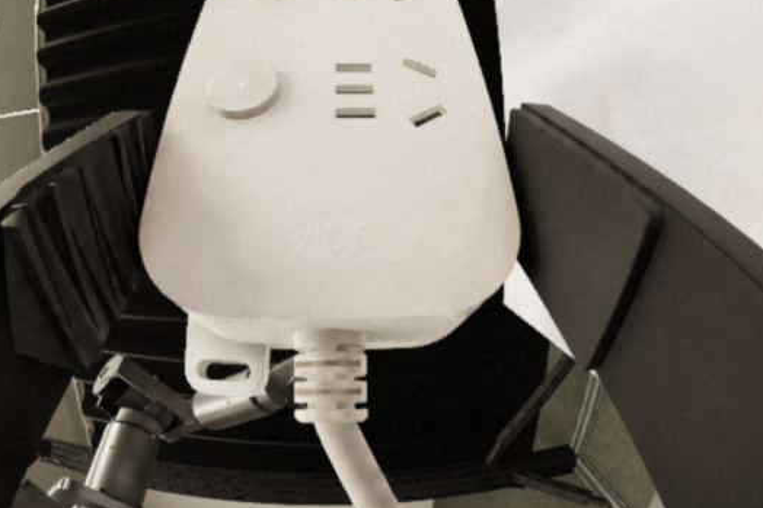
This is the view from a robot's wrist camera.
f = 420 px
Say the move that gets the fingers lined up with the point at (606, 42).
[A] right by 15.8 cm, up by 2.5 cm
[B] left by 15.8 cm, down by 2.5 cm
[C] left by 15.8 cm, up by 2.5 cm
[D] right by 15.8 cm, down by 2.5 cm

A

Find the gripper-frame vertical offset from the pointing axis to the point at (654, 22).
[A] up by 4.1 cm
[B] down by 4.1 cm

A

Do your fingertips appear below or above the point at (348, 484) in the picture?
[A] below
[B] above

B

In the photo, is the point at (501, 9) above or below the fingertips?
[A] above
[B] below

A

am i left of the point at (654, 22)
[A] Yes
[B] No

A

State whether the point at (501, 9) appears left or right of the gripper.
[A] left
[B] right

B

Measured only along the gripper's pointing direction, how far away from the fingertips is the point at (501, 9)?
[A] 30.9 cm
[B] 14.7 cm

A

